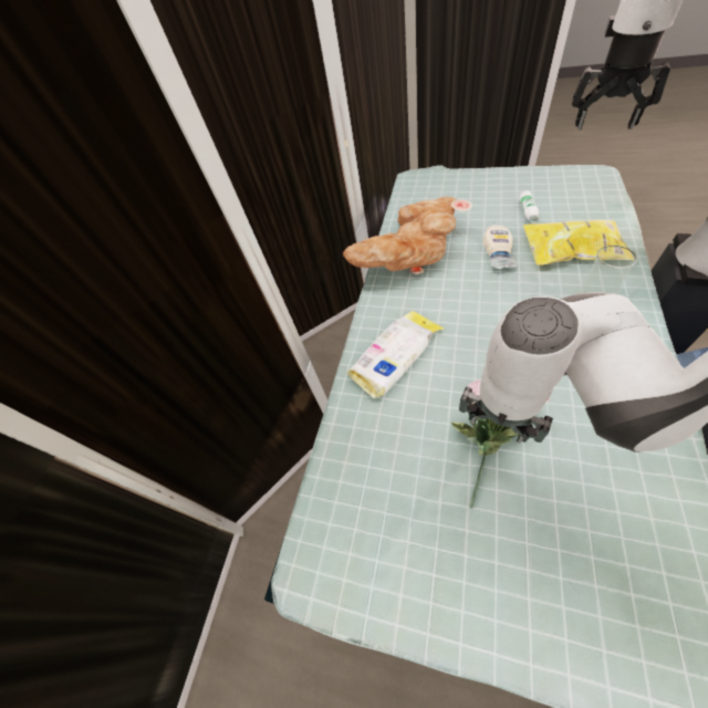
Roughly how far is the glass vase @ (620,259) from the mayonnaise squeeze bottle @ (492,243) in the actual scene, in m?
0.366m
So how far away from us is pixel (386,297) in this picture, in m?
0.996m
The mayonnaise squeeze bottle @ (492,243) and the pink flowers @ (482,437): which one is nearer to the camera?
the pink flowers
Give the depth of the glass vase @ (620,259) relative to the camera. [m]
0.672m
